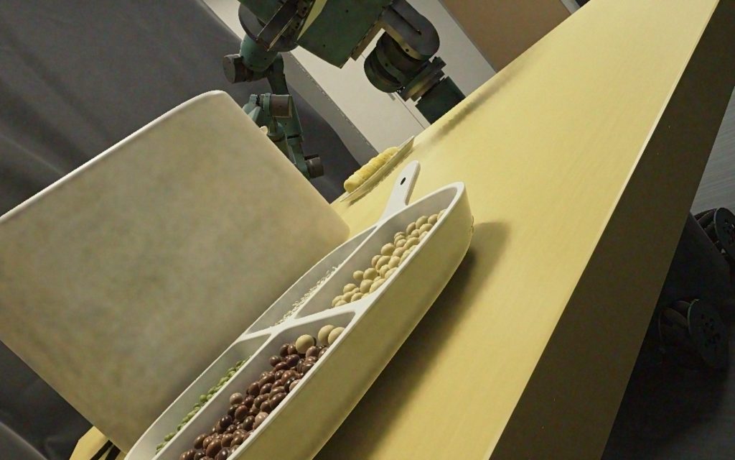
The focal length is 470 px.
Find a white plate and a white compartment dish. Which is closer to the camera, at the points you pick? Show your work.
White plate: at (408, 144), depth ≈ 73.2 cm
White compartment dish: at (308, 379), depth ≈ 11.6 cm
Compare the depths: 11.6 < 73.2
Closer to the camera: white compartment dish
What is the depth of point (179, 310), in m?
0.29
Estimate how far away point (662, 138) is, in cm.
14.6
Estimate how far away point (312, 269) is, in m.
0.29
